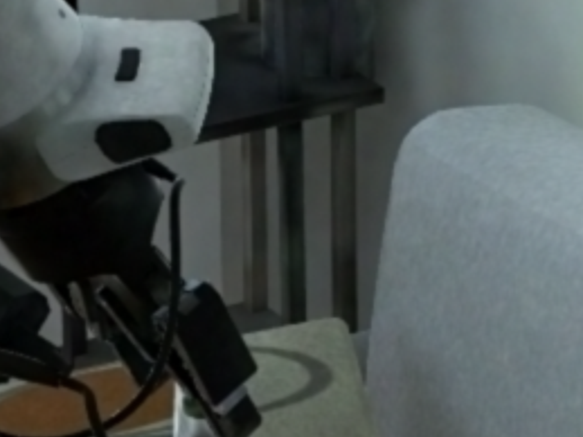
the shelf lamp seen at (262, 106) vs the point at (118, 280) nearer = point at (118, 280)
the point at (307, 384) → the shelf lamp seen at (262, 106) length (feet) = 1.6
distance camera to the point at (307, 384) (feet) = 12.6
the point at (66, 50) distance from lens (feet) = 7.5
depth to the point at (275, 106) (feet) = 14.1
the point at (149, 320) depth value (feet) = 7.8
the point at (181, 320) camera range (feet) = 7.7
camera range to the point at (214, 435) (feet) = 8.0
